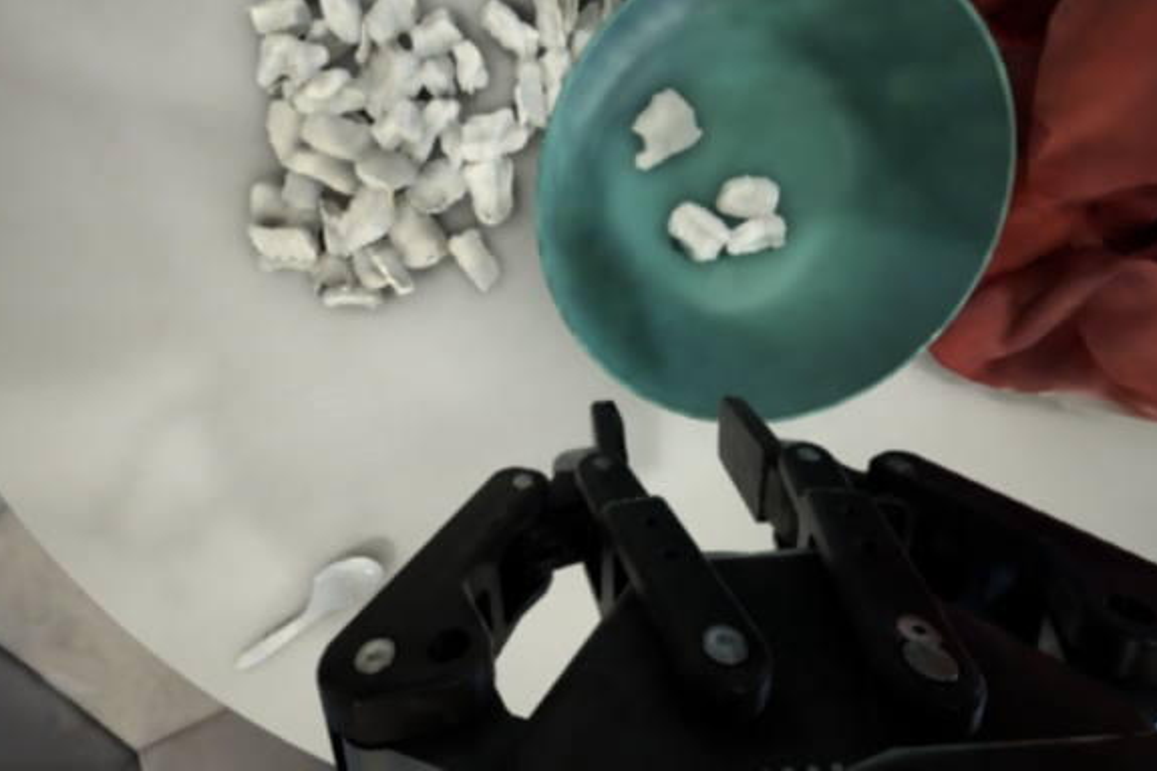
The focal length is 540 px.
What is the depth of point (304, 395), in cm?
28.6
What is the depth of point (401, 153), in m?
0.228
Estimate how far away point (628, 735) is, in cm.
6.5
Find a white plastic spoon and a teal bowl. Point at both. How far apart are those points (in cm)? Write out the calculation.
White plastic spoon: pixel (349, 576), depth ≈ 32.7 cm
Teal bowl: pixel (908, 153), depth ≈ 22.5 cm
Offset across the image ≈ 35.8 cm
Depth offset = 32.7 − 22.5 = 10.2 cm
Straight-line distance = √(offset across the image² + depth offset²) = √(35.8² + 10.2²) = 37.2 cm
